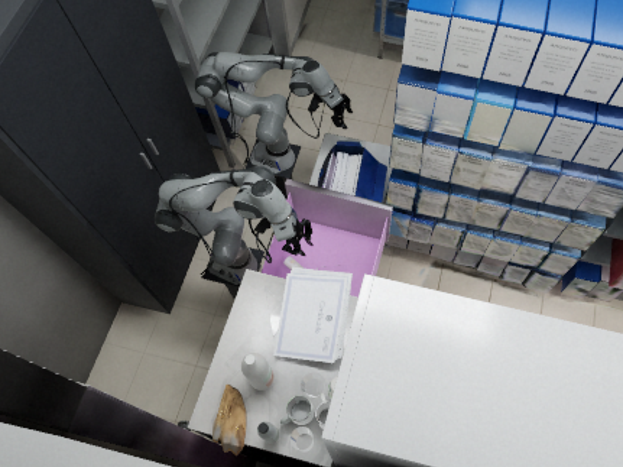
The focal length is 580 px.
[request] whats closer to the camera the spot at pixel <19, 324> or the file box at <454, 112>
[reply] The file box at <454, 112>.
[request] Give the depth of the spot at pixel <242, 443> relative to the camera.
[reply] About 1.84 metres.
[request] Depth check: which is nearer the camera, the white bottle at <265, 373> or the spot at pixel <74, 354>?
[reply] The white bottle at <265, 373>.
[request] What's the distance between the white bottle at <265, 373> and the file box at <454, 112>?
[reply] About 1.11 metres.
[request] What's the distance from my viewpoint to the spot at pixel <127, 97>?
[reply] About 2.46 metres.
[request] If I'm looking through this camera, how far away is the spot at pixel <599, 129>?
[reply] About 1.90 metres.
